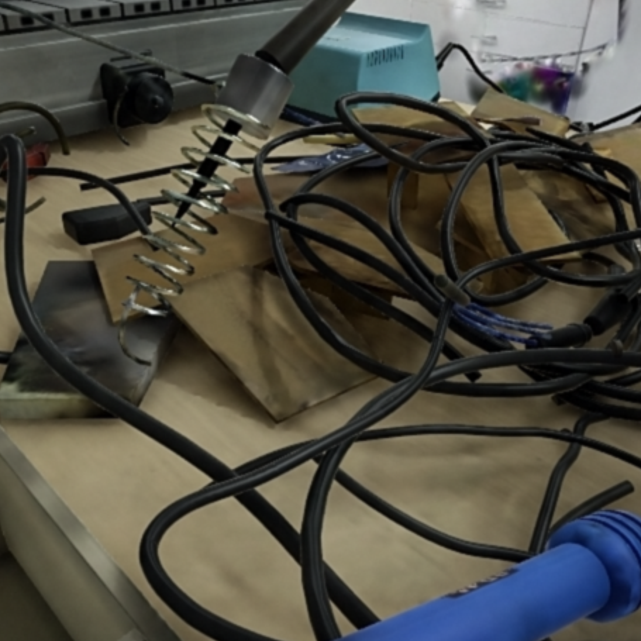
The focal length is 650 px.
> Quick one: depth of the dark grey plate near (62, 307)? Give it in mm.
334 millimetres.
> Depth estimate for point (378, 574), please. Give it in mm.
225 millimetres.
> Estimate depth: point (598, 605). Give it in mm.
164 millimetres.
